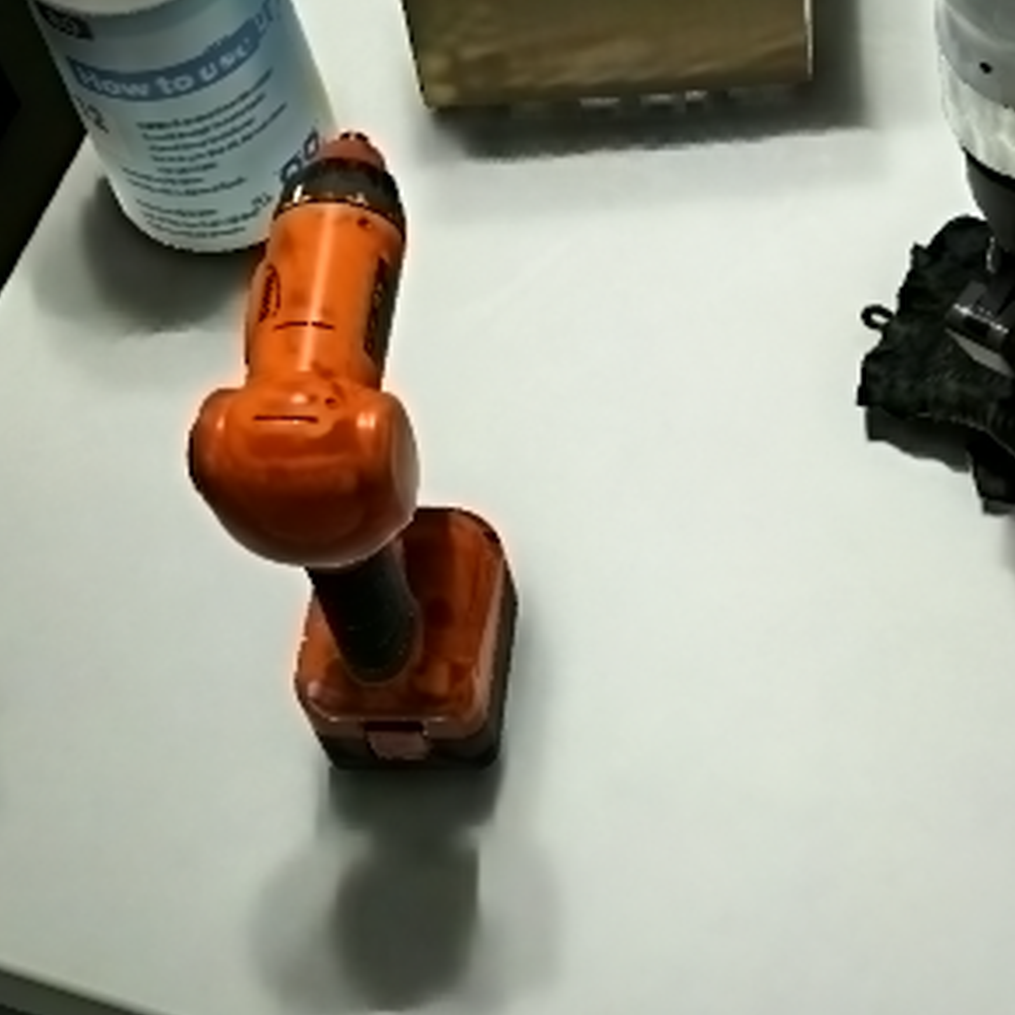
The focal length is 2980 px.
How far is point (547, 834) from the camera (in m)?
1.221
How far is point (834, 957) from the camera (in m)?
1.184
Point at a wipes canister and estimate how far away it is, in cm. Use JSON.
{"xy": [176, 120], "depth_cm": 130.2}
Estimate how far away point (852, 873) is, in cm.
120.2
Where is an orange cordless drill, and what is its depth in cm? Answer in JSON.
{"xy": [390, 677], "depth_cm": 117.1}
